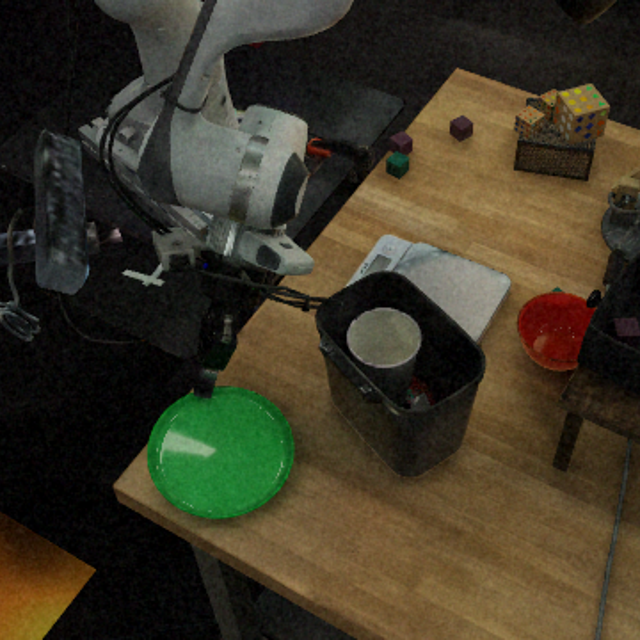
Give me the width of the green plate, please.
176mm

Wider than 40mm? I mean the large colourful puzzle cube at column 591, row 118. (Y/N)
Y

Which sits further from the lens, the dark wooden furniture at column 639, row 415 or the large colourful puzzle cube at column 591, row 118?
the large colourful puzzle cube

